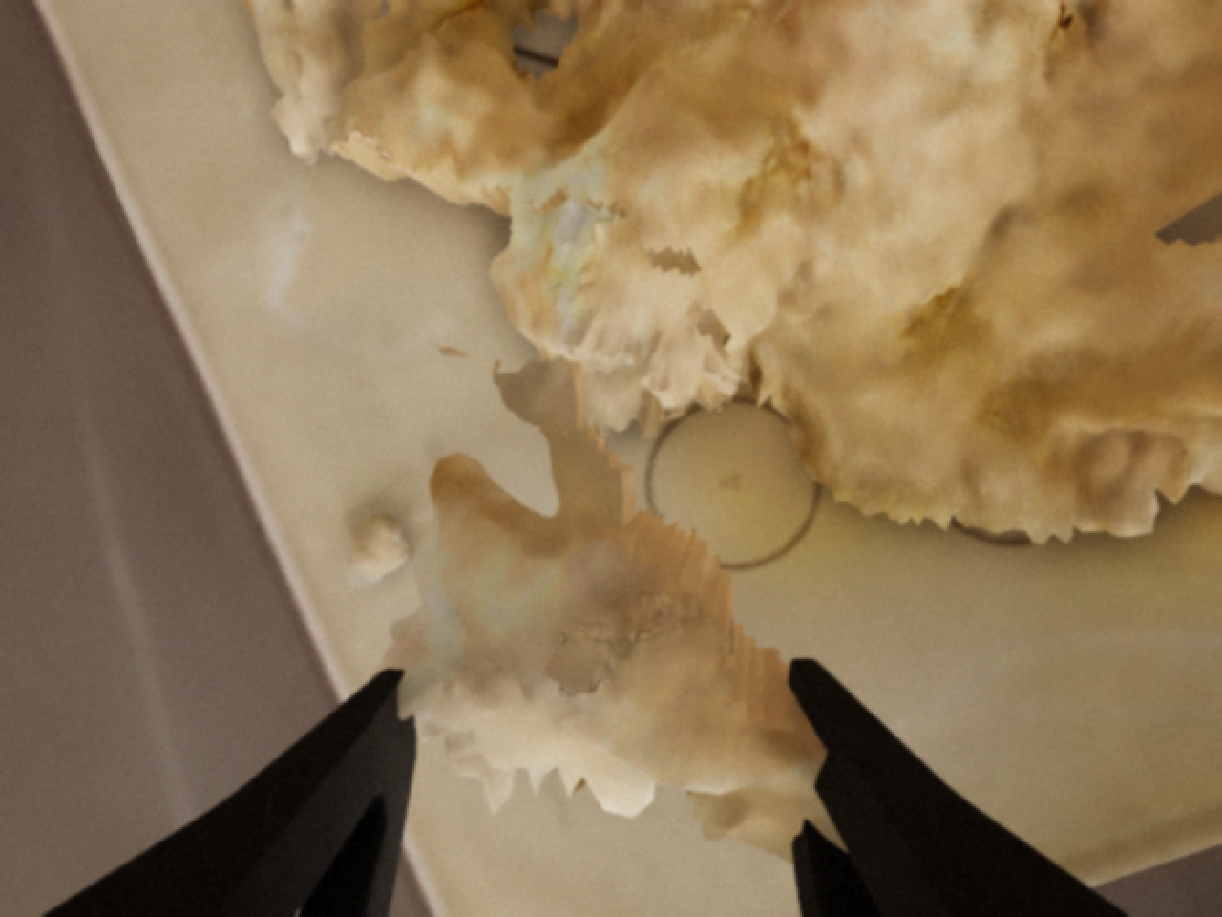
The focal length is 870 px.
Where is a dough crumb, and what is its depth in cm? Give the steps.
Pixel: (371, 558)
Opposite edges: (345, 561), (400, 533)
Apparent span = √((400 − 345)² + (561 − 533)²) = 62 px
Actual span ≈ 1.7 cm
Depth = focal length × actual span / apparent span = 870 × 1.7 / 62 = 23.9 cm
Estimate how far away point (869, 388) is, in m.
0.20
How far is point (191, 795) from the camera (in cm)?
26.5
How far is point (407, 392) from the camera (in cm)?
24.3
